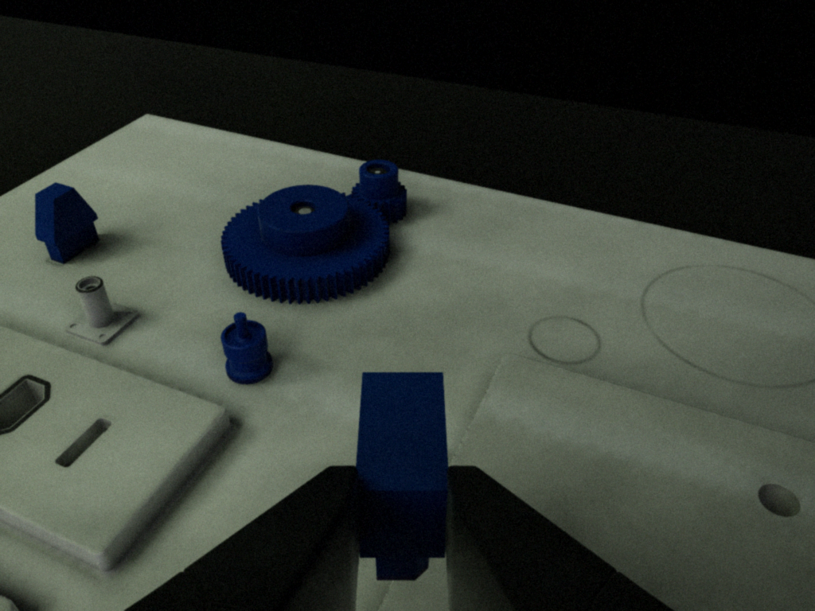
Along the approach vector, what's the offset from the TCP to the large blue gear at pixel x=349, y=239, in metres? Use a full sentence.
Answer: The remaining forward travel before the fingers are even with the large blue gear at pixel x=349, y=239 is 0.167 m.
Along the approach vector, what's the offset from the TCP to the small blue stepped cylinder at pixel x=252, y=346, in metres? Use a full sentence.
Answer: The remaining forward travel before the fingers are even with the small blue stepped cylinder at pixel x=252, y=346 is 0.109 m.
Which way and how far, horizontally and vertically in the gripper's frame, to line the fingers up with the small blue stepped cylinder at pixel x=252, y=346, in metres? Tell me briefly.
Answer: You'd move 0.044 m left and 0.011 m down.
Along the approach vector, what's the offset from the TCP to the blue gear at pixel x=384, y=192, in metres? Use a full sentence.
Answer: The remaining forward travel before the fingers are even with the blue gear at pixel x=384, y=192 is 0.191 m.
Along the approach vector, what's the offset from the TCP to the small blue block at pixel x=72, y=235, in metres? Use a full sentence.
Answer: The remaining forward travel before the fingers are even with the small blue block at pixel x=72, y=235 is 0.170 m.
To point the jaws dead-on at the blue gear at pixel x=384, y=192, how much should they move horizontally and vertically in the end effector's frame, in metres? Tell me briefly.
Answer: Move the gripper 0.007 m left and 0.027 m up.
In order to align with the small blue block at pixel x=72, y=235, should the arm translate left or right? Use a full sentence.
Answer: With the gripper as reference, the small blue block at pixel x=72, y=235 sits to the left.
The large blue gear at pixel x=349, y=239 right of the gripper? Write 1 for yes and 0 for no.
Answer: 0
